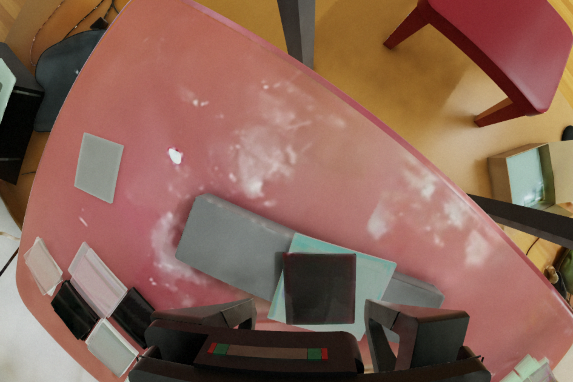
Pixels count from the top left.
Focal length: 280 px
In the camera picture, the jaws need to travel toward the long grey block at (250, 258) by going up.
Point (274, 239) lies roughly 54 millimeters from the fingertips.
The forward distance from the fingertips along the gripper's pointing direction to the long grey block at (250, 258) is 34 millimeters.
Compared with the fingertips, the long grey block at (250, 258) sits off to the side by 42 millimeters to the left.
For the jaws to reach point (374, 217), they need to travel 48 millimeters to the right, 45 millimeters up and 57 millimeters forward.
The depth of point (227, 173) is 206 millimeters.
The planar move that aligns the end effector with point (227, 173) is 62 millimeters to the left and 79 millimeters up.
